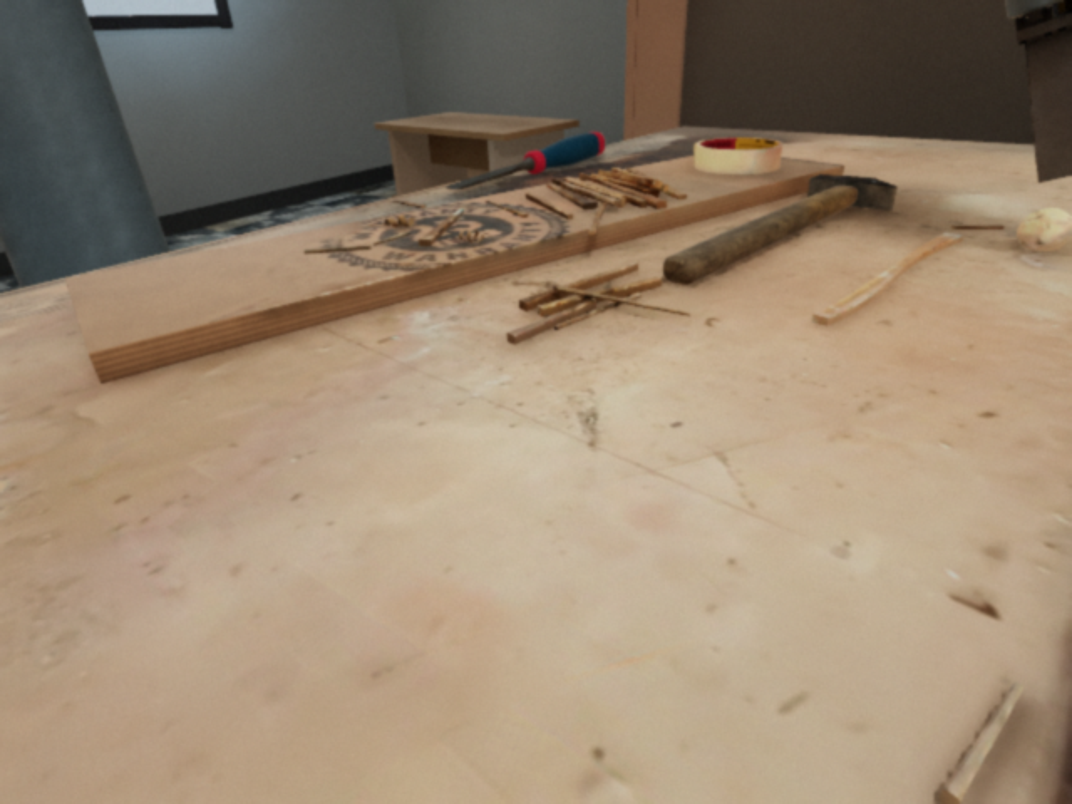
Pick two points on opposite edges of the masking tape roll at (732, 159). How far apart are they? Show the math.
True size ≈ 8.5 cm
Opposite edges: (693, 155), (780, 155)
Apparent size = 780 - 693 = 87 px
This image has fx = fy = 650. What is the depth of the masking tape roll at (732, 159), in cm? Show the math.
Distance from the camera = focal length * true size / apparent size = 650 * 8.5 / 87 = 63.5 cm
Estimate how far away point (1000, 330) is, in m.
0.352
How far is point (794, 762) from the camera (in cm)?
15.2
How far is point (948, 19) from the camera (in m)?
1.037
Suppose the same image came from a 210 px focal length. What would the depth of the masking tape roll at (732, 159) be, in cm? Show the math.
Distance from the camera = focal length * true size / apparent size = 210 * 8.5 / 87 = 20.5 cm
